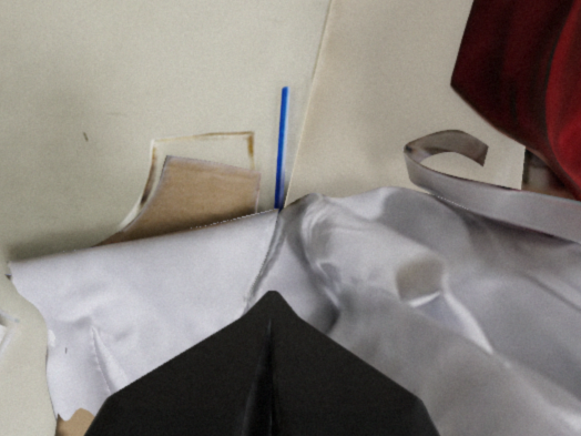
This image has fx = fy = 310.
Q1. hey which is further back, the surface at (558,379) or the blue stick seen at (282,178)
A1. The blue stick seen at (282,178).

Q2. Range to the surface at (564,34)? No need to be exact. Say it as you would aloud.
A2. Fifteen centimetres.

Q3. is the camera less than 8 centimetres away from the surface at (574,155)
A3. No.

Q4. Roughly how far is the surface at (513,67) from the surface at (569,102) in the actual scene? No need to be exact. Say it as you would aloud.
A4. Nine centimetres.

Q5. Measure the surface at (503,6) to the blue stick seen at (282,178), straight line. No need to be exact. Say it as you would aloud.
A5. Eighteen centimetres.

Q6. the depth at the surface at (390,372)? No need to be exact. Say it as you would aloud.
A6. Fourteen centimetres.

